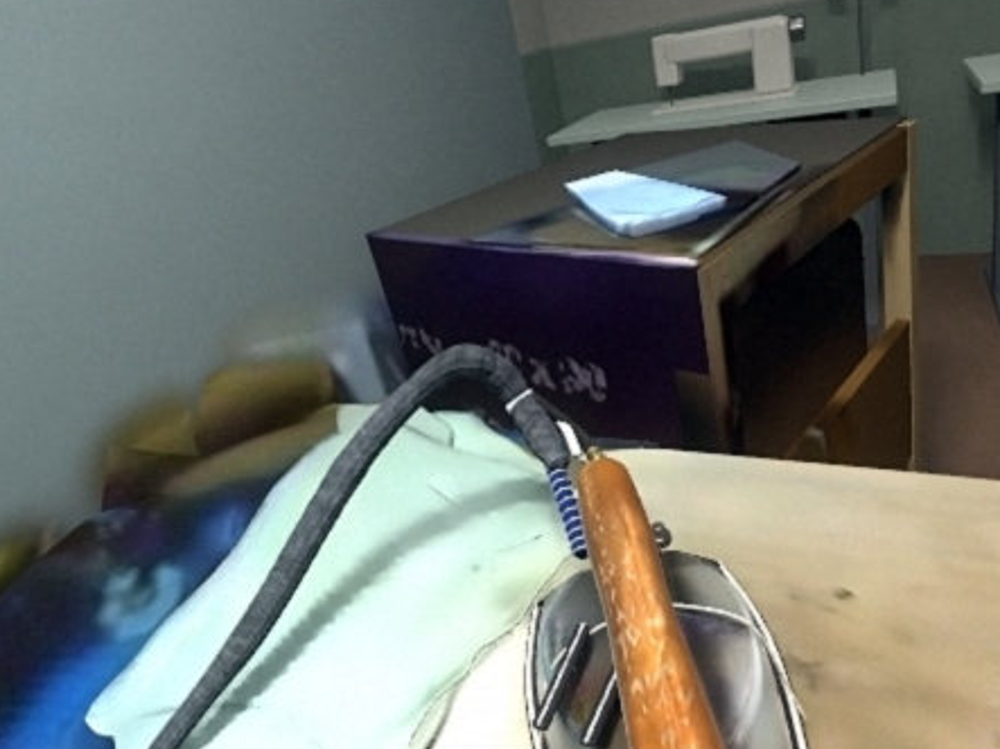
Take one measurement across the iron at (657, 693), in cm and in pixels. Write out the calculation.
Real size ≈ 13.4 cm
Edges: (526, 715), (787, 673)
Size in the image = √((787 − 526)² + (715 − 673)²) = 264 px
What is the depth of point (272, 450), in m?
0.633
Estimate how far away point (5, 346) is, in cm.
57.2
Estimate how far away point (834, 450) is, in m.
0.898
